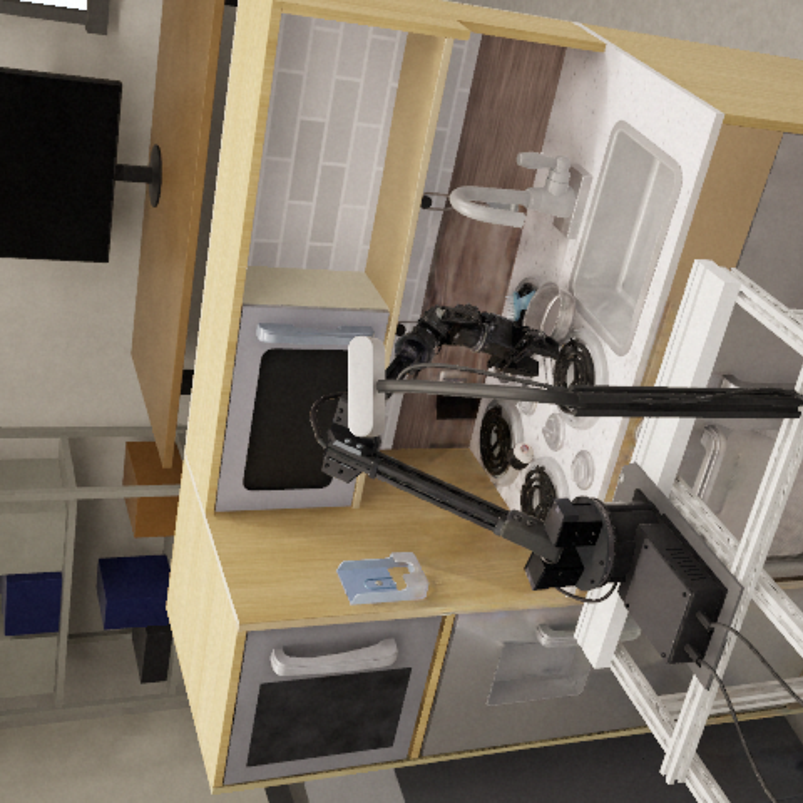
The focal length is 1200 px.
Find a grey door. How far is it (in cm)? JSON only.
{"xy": [355, 693], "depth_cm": 158.7}
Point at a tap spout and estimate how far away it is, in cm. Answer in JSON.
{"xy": [467, 193], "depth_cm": 153.2}
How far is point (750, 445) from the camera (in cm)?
166.1
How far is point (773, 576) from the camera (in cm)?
180.7
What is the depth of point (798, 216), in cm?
146.4
